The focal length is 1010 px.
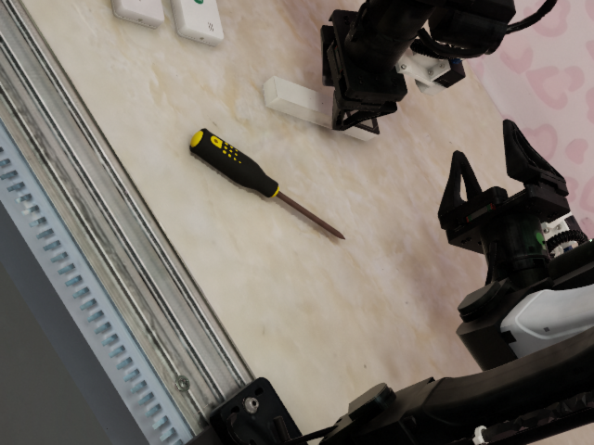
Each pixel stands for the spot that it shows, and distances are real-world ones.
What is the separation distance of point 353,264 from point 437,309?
0.132 m

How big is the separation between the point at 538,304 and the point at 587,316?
0.067m

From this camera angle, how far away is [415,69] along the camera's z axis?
105.5cm

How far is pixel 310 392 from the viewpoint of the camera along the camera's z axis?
0.939 m

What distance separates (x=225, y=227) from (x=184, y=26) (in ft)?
0.715

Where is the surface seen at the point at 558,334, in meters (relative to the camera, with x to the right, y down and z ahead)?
(0.200, 0.086, 0.774)

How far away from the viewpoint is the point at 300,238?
102.4cm

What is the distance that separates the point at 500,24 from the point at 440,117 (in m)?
0.356

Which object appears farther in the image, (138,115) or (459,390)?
(138,115)

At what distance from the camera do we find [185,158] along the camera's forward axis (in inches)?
37.73

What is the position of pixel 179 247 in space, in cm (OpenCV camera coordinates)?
(-10.5, 2.2, 90.4)

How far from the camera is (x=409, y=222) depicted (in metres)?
1.172

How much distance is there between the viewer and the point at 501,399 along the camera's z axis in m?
0.699

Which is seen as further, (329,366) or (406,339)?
(406,339)

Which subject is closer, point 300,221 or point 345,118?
point 300,221

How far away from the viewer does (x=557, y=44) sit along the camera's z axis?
1.415 m

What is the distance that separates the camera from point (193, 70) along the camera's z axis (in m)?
1.023
